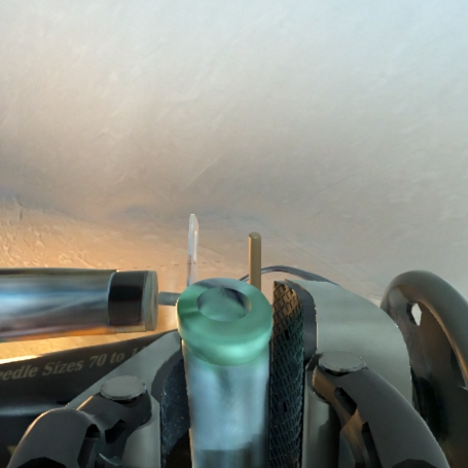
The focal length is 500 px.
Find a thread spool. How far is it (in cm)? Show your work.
Location: (235, 441)
Opposite edges: (187, 394), (268, 394)
Size in pixels = 268 - 187 = 81 px
Actual size ≈ 1.9 cm
Depth = focal length * actual size / size in pixels = 500 * 1.9 / 81 = 11.7 cm
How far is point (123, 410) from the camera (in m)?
0.082
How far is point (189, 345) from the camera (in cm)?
11.1
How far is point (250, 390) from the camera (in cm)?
11.5
